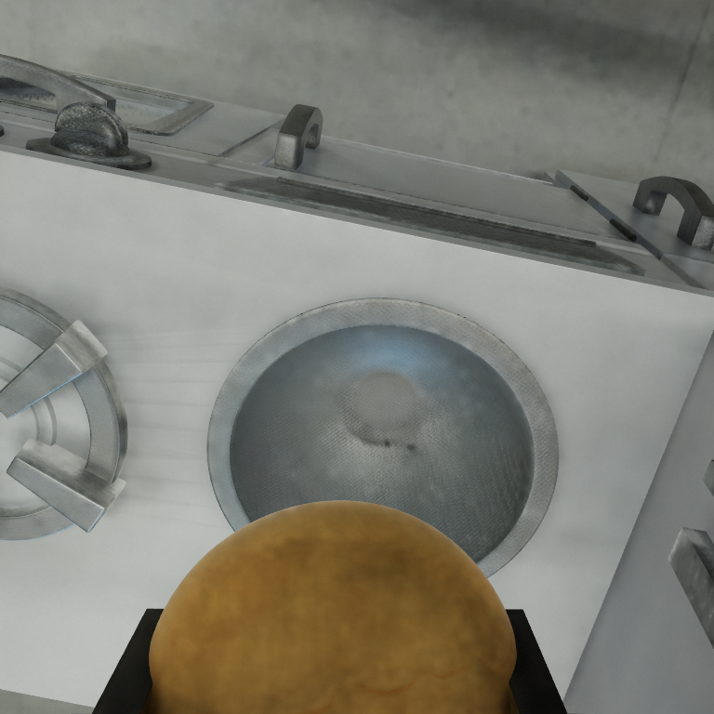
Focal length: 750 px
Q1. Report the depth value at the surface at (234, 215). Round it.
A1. Roughly 31 centimetres from the viewpoint.

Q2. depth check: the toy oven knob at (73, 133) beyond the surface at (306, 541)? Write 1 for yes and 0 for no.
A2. 1

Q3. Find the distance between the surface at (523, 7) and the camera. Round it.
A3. Its depth is about 67 centimetres.

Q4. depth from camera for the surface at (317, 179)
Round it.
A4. About 41 centimetres.

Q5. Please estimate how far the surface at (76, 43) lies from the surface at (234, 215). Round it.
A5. approx 51 centimetres

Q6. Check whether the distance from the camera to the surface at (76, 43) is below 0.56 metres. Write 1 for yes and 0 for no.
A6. 0

